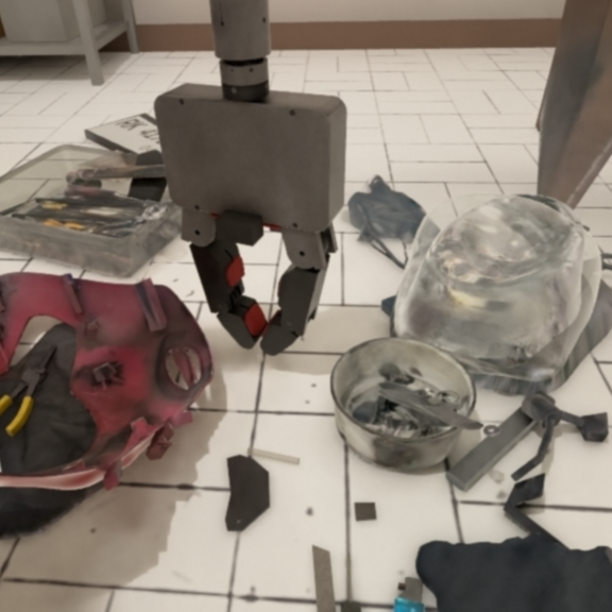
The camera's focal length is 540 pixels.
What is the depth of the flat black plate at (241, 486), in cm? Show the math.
Real size ~ 3.7 cm
Edges: (230, 492), (269, 493)
Size in pixels = sqrt((269 - 230)**2 + (493 - 492)**2) = 39 px
Distance from the camera = focal length * real size / size in pixels = 540 * 3.7 / 39 = 51.2 cm
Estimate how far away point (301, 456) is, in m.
0.556
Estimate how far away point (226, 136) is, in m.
0.492
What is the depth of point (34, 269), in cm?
84.8
